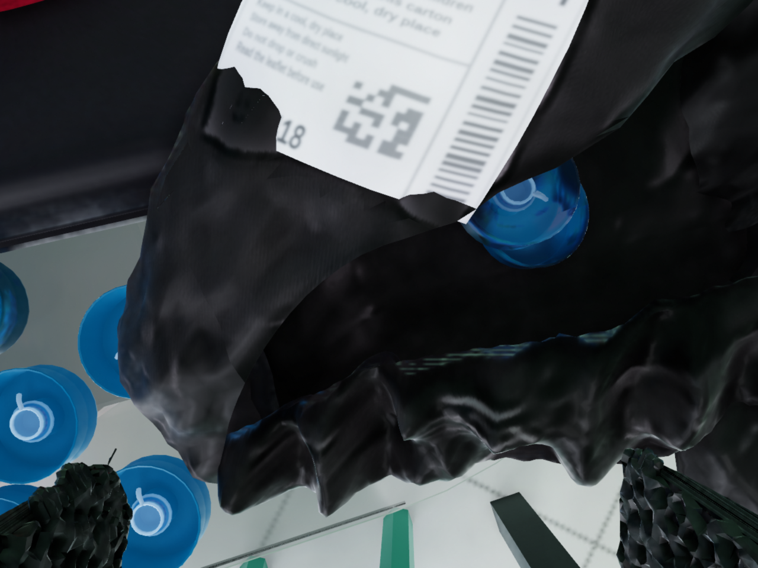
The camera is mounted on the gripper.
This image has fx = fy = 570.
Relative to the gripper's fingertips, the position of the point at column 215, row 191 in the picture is higher.
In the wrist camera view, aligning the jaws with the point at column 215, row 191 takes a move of 52 mm to the left and 19 mm up.
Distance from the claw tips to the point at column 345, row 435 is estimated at 161 mm.
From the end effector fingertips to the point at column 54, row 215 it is 230 mm.
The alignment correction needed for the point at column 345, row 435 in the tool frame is 11 mm to the left and 94 mm down.
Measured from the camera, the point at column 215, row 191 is 196 mm away.
